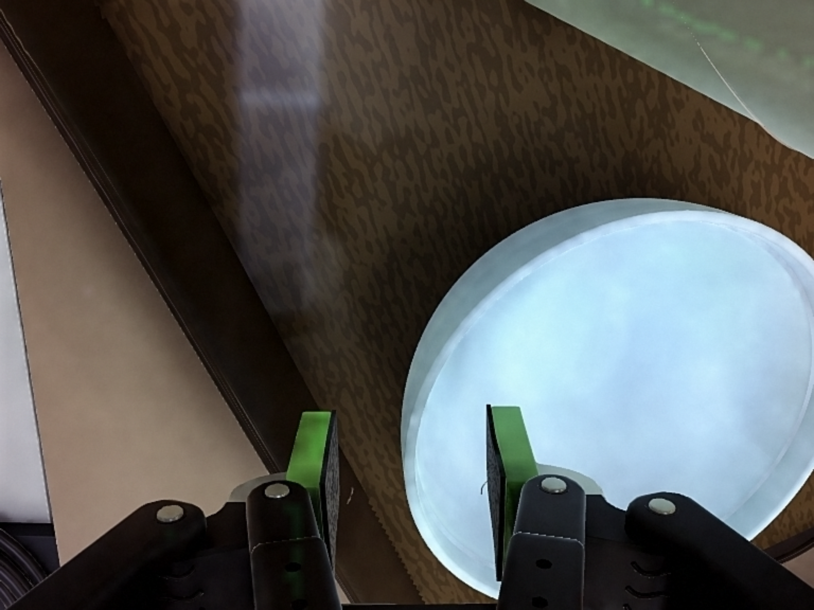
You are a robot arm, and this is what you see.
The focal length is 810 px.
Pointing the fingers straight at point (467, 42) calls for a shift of 1.4 centimetres to the right and 9.3 centimetres up.
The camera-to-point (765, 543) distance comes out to 30.6 centimetres.
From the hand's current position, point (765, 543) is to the right.
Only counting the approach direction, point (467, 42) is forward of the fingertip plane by 3.3 centimetres.
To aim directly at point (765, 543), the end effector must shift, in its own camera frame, down.
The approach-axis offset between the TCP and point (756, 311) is 2.9 centimetres.
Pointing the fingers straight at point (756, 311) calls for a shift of 9.3 centimetres to the right and 2.4 centimetres up.
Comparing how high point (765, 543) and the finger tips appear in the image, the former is lower.
